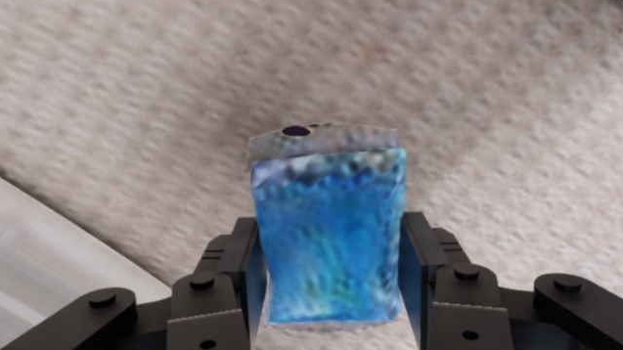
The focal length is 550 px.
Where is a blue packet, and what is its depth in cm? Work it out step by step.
Position in the image: (329, 264)
Edge pixels: (259, 227), (399, 227)
Apparent size = 399 - 259 = 140 px
Real size ≈ 3.8 cm
Distance from the camera = focal length × real size / apparent size = 550 × 3.8 / 140 = 14.9 cm
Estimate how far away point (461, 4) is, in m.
0.167
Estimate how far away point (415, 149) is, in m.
0.187
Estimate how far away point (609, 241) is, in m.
0.207
